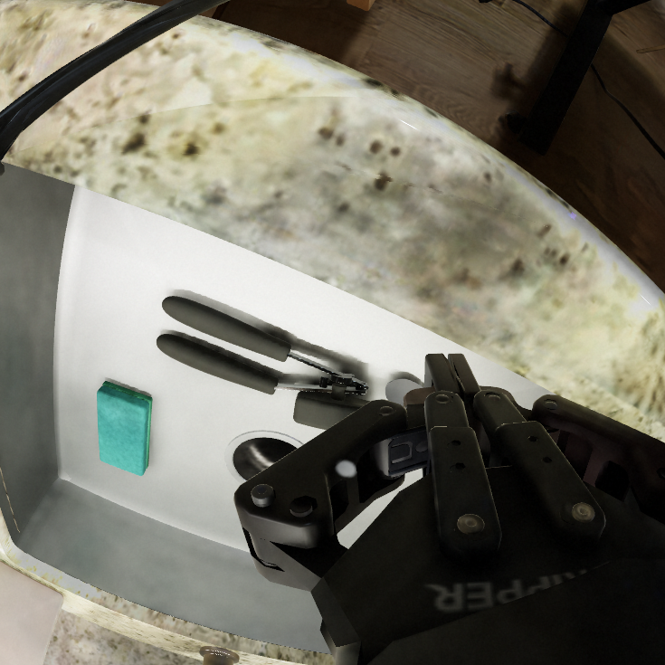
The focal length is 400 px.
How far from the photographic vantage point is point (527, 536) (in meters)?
0.067

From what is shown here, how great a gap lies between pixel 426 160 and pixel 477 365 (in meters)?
0.247

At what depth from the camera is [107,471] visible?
43.4cm

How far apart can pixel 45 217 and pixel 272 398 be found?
0.268 m

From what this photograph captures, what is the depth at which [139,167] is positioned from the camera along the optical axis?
152mm

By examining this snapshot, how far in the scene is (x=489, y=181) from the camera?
14.9 cm

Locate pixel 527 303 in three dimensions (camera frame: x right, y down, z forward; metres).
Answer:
(0.089, -0.015, 0.171)

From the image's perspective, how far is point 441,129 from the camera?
14.4 centimetres

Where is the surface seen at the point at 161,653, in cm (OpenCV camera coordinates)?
(-23.7, 40.1, 37.0)

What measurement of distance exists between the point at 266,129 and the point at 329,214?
44 millimetres

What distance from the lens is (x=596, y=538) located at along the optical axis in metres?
0.060

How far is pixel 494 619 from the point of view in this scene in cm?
3.4

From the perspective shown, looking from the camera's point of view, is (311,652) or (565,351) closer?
(565,351)

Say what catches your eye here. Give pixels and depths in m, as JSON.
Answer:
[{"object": "green sponge", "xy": [114, 416], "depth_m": 0.368}, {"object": "black utensil", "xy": [312, 401], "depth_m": 0.331}]

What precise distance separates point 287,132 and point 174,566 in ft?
1.618

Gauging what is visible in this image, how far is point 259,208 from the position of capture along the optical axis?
0.522 ft

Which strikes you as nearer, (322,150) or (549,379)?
(322,150)
